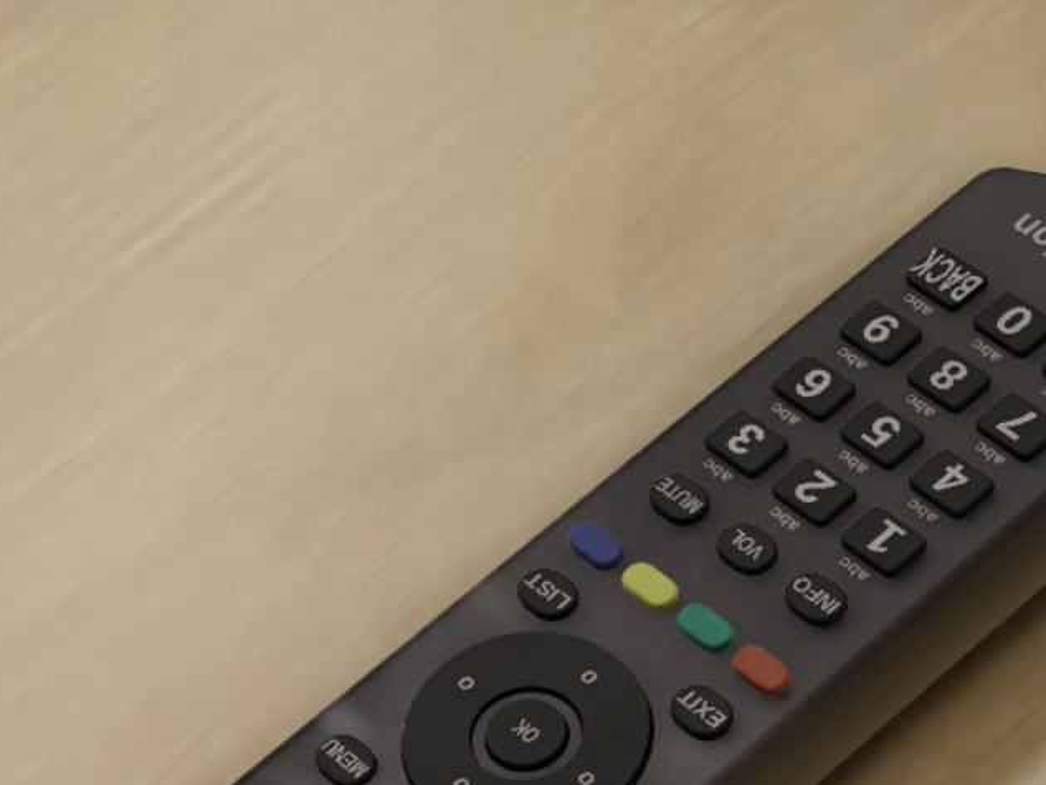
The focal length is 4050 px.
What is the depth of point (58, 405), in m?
0.578
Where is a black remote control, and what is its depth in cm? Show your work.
Pixel: (628, 780)
Opposite edges: (585, 494), (819, 780)
Span in pixels = sqrt((819 - 585)^2 + (780 - 494)^2) = 370 px
Physical span: about 4.8 cm
Depth = focal length * physical span / span in pixels = 4050 * 4.8 / 370 = 52.5 cm
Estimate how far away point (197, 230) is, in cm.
59.6
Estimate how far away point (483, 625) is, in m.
0.514
